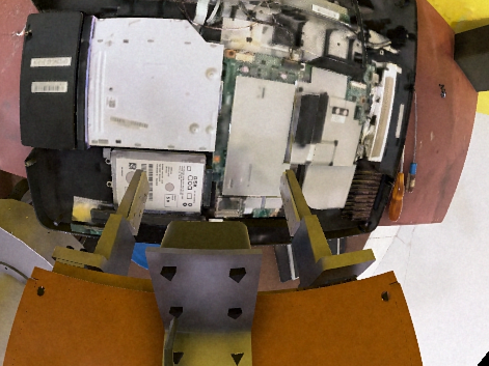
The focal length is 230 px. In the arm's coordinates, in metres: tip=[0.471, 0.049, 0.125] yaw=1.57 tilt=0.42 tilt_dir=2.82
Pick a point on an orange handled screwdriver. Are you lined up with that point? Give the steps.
Orange handled screwdriver: at (392, 214)
Where the gripper would land: (203, 147)
Gap right in the picture ≈ 0.320 m
Gap up in the picture ≈ -0.131 m
Picture right, in the arm's axes = (cos(yaw), sin(yaw)) = (cos(1.57), sin(1.57)) = (0.001, 1.000)
Picture up, in the arm's axes = (-sin(yaw), cos(yaw)) = (-1.000, 0.001)
Move = gap right * picture right + gap up * picture up = 0.320 * (0.001, 1.000) + (-0.131) * (-1.000, 0.001) = (0.131, 0.320) m
New position = tip + move = (0.471, 0.049) + (0.131, 0.320) = (0.602, 0.369) m
Distance to move = sqrt(0.131^2 + 0.320^2) = 0.346 m
Lined up (within 0.02 m)? 0.346 >= 0.02, so no
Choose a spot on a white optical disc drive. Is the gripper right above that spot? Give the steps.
White optical disc drive: at (117, 85)
Where the gripper would land: (203, 147)
Gap right in the picture ≈ -0.082 m
Gap up in the picture ≈ 0.064 m
Picture right, in the arm's axes = (cos(yaw), sin(yaw)) = (cos(1.57), sin(1.57)) = (0.001, 1.000)
Picture up, in the arm's axes = (-sin(yaw), cos(yaw)) = (-1.000, 0.001)
Move = gap right * picture right + gap up * picture up = -0.082 * (0.001, 1.000) + 0.064 * (-1.000, 0.001) = (-0.064, -0.082) m
New position = tip + move = (0.471, 0.049) + (-0.064, -0.082) = (0.407, -0.033) m
Distance to move = sqrt((-0.064)^2 + (-0.082)^2) = 0.104 m
Lined up (within 0.02 m)? 0.104 >= 0.02, so no
